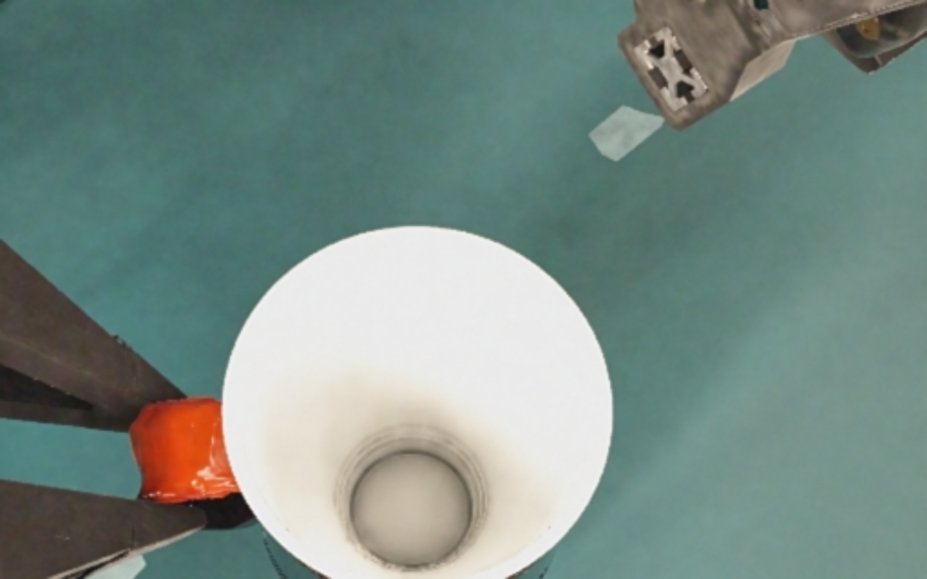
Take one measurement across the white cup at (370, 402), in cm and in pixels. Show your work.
True span ≈ 8.1 cm
Edge pixels: (223, 402), (611, 402)
Apparent span = 611 - 223 = 388 px
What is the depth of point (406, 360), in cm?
52.4
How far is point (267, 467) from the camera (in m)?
0.49
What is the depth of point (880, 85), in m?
0.65
